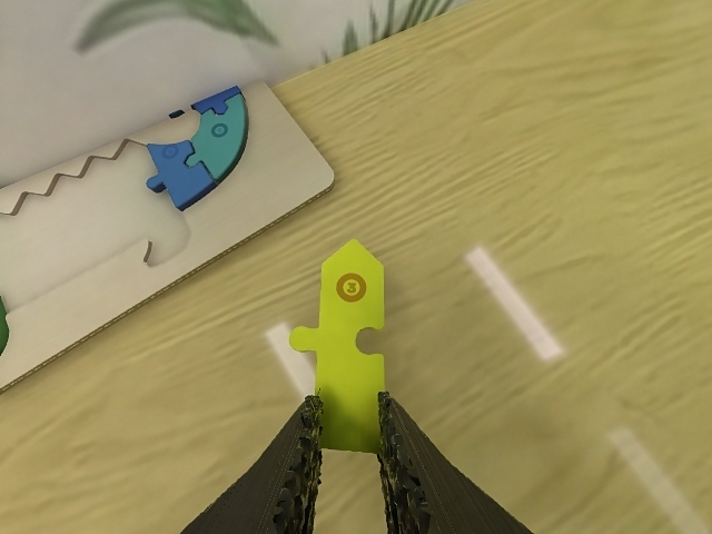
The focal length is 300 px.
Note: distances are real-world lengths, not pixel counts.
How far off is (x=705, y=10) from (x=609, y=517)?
319 mm

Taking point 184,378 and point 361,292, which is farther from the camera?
point 184,378

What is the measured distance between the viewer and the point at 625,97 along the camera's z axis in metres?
0.187

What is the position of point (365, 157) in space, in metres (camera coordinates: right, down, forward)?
(0.006, -0.067, 0.183)

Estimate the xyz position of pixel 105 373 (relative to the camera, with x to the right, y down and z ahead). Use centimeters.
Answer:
(-13.1, 5.5, 15.5)

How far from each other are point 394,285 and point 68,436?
0.591 ft

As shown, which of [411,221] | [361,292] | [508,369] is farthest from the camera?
[411,221]

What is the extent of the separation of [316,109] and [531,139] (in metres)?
0.136

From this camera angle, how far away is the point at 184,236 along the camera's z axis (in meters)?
0.171

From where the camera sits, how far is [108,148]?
18.5cm

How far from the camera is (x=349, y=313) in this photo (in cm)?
9.9

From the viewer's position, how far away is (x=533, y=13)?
208 mm

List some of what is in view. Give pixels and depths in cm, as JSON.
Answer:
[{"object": "wooden crocodile puzzle board", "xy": [57, 250], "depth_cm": 17.2}]

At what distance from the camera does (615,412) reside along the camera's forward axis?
14.1cm

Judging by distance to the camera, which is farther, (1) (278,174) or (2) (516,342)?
(1) (278,174)

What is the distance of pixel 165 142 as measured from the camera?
0.606 feet

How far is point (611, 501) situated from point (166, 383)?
0.216 metres

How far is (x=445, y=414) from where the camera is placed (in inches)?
5.65
